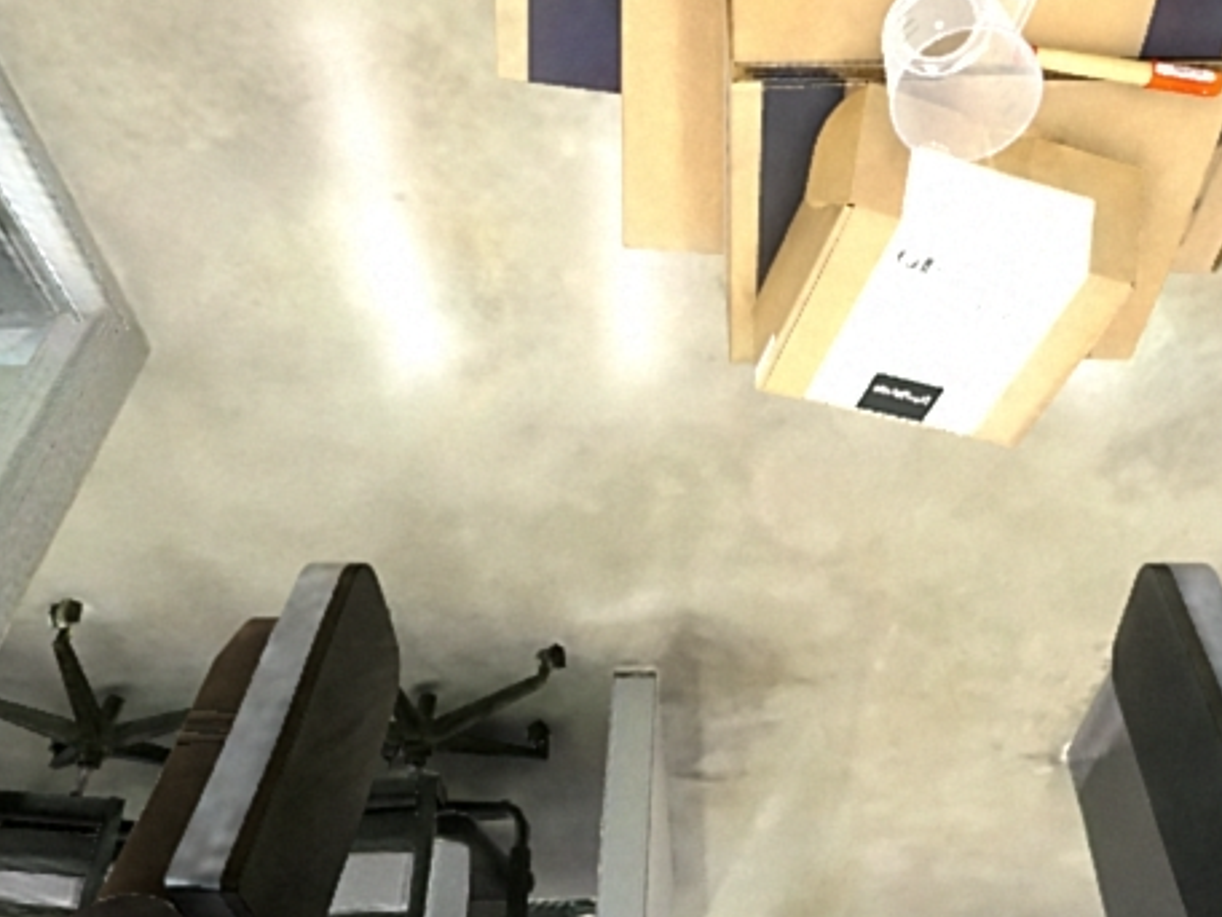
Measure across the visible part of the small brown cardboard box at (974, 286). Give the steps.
True size: about 21.6 cm
Opposite edges: (789, 227), (1106, 328)
Size in pixels = sqrt((1106 - 789)^2 + (328 - 227)^2) = 333 px
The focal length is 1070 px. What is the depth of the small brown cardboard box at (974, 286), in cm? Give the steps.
Depth = focal length * true size / size in pixels = 1070 * 21.6 / 333 = 69.4 cm
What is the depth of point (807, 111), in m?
0.67
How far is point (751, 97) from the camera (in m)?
0.66
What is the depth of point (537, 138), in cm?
151.1
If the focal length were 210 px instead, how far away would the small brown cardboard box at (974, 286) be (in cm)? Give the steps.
Depth = focal length * true size / size in pixels = 210 * 21.6 / 333 = 13.6 cm
